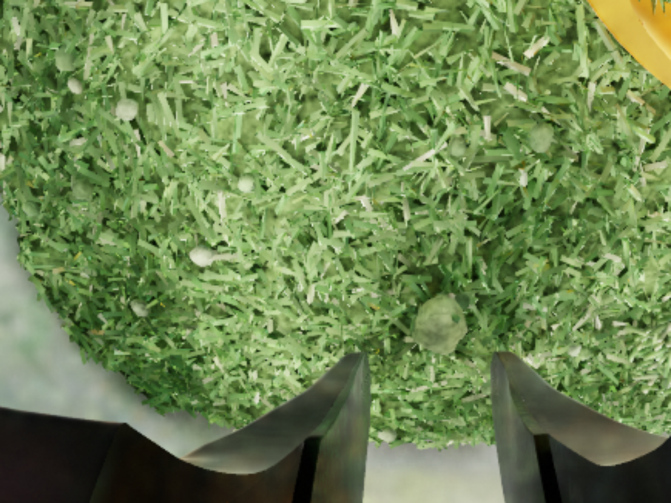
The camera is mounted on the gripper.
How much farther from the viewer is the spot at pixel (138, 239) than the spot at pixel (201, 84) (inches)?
by 1.1 in
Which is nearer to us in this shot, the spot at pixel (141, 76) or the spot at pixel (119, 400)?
The spot at pixel (141, 76) is closest.
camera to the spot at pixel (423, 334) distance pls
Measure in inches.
Roughly 5.4 in from the viewpoint.
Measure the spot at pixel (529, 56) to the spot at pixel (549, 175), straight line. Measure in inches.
roughly 1.1 in
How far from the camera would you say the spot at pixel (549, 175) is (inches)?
Somewhere near 4.6 in.
